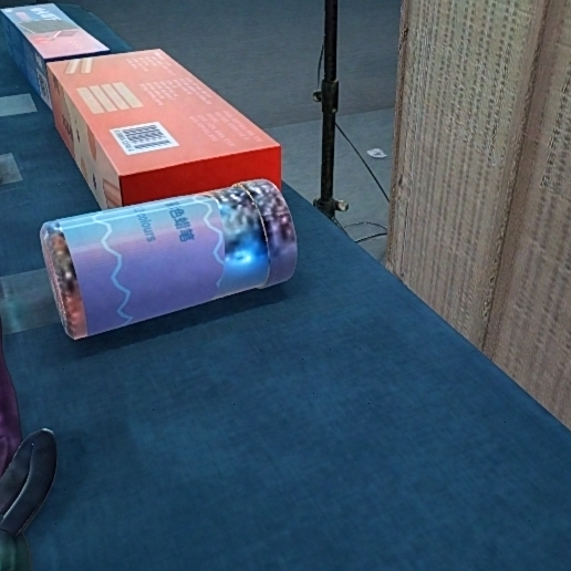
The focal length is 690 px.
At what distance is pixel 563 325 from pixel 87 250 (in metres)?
0.881

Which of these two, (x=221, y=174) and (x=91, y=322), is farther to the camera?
(x=221, y=174)

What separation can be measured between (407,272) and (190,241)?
1325 mm

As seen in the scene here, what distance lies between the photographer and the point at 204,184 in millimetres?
364

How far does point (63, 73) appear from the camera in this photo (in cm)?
48.6

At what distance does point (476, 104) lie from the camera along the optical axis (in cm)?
116.0

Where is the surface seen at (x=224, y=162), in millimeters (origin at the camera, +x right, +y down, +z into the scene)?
(-33, -66, 363)

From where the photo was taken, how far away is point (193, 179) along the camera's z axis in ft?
1.182

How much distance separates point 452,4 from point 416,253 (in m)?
0.533

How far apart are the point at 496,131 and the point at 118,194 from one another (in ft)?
2.930

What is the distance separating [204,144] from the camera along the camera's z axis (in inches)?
14.73

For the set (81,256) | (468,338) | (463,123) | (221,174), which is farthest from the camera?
(468,338)

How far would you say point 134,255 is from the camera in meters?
0.292

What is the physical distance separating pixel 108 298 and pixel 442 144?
3.678 ft

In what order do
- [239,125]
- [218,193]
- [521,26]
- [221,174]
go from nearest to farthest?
[218,193] → [221,174] → [239,125] → [521,26]

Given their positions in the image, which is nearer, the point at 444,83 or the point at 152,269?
the point at 152,269

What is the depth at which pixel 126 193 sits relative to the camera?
34.8 centimetres

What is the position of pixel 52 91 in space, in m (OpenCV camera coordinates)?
(-0.174, -0.145, 0.509)

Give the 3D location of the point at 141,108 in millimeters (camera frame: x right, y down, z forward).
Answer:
(-89, -109, 423)

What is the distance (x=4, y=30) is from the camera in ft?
2.253

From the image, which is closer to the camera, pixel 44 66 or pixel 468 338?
pixel 44 66

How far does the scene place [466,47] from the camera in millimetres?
1165

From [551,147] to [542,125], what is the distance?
3.7 centimetres
